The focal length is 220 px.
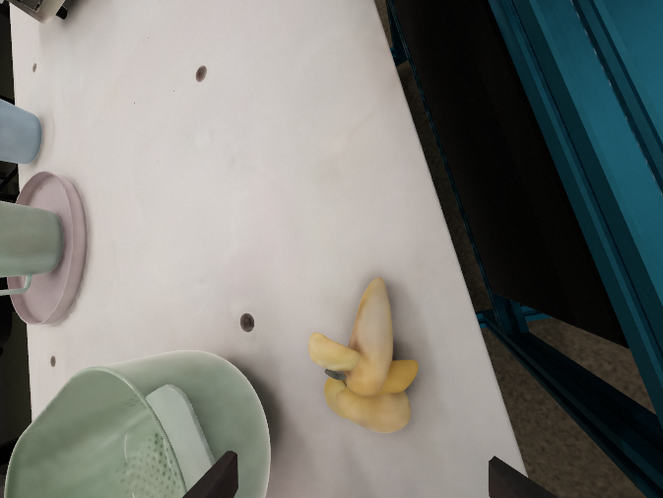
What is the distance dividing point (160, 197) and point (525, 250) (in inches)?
18.31

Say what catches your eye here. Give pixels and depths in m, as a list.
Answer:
- purple round plate (52,186): 0.434 m
- yellow toy (371,394): 0.138 m
- green cup (0,249): 0.341 m
- blue bowl (9,139): 0.436 m

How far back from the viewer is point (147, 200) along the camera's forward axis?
31.3 cm

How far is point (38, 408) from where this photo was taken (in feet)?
1.350

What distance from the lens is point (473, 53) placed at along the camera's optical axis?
0.803 feet

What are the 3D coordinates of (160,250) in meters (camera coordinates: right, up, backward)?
(-0.216, -0.005, -0.295)

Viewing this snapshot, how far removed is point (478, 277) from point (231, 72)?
86.6cm

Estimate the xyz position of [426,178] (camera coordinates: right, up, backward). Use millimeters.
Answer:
(74, 52, -165)

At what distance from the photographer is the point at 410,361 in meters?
0.146

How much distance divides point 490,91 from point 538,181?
11.6 cm

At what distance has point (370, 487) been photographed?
0.536 feet

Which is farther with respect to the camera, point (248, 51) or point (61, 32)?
point (61, 32)

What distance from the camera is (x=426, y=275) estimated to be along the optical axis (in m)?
0.159

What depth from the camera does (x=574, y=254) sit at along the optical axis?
0.551 feet

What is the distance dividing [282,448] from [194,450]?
12.6 centimetres

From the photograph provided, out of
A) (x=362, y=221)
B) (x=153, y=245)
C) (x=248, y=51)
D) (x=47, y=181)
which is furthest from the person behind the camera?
(x=47, y=181)

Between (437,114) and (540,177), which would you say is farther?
(437,114)

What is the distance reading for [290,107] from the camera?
224mm
